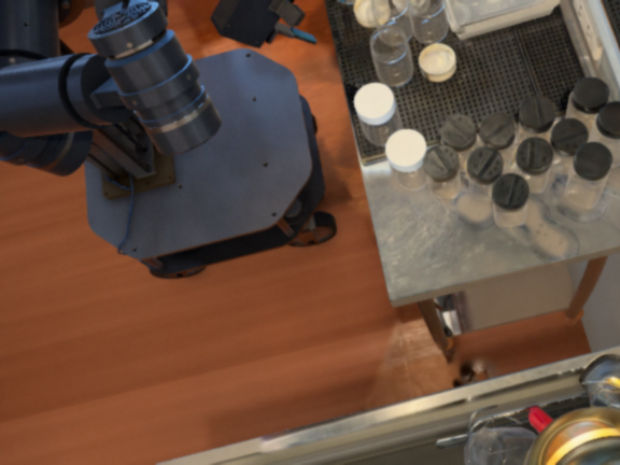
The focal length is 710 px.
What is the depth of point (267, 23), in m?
1.053
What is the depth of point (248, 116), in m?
1.844
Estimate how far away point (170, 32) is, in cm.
70.2
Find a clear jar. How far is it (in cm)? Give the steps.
Pixel: (389, 58)
Edges: (384, 24), (399, 86)
Size in the image = √((399 − 384)² + (86 − 24)²) = 64 px
Physical size ≈ 10.2 cm
Depth = focal length × physical size ÷ size in the image = 710 × 10.2 ÷ 64 = 113.2 cm
